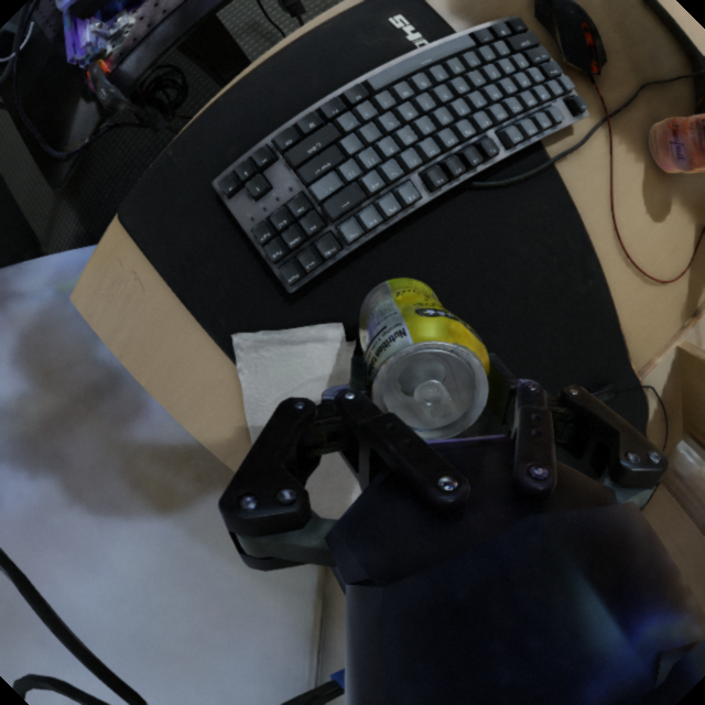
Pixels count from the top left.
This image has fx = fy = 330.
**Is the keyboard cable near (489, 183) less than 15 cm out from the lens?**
No.

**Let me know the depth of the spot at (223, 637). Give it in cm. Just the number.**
46.3

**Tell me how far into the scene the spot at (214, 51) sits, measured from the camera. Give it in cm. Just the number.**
35.4

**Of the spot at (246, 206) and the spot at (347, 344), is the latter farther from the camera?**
Yes.

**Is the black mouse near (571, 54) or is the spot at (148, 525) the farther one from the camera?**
spot at (148, 525)

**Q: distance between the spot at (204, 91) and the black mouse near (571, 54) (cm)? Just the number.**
113.4

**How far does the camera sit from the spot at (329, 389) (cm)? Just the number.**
13.7

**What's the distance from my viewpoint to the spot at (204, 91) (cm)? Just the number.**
80.9

